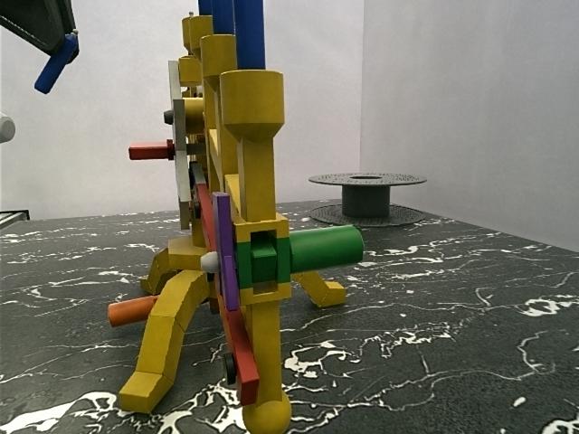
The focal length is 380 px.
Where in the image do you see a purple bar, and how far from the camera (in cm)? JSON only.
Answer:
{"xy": [220, 210], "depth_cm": 11.9}

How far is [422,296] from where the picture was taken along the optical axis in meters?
0.325

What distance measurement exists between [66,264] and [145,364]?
0.939 feet

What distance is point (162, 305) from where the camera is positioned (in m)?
0.216

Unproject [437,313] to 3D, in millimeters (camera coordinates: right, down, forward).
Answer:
(114, 74, 293)

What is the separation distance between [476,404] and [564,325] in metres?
0.129

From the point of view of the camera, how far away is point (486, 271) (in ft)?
1.251

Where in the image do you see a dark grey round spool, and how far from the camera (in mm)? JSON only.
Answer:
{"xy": [357, 187], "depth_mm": 628}

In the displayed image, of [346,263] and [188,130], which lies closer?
[346,263]

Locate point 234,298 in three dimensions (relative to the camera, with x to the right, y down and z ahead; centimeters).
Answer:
(-1.7, 2.6, 12.0)

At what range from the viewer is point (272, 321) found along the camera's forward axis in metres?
0.133

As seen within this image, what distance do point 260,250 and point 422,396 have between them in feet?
0.449

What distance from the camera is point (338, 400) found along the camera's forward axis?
0.647ft

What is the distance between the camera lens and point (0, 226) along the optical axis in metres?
0.662

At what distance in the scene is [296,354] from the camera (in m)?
0.239

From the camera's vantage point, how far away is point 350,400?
197 mm

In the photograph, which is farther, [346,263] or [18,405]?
[18,405]

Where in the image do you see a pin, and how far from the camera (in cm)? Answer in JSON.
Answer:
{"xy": [336, 248], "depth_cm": 13.2}

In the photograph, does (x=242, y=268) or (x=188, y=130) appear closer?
(x=242, y=268)

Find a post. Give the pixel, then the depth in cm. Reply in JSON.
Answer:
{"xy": [242, 99], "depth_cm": 11.2}

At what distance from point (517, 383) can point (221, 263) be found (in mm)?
186
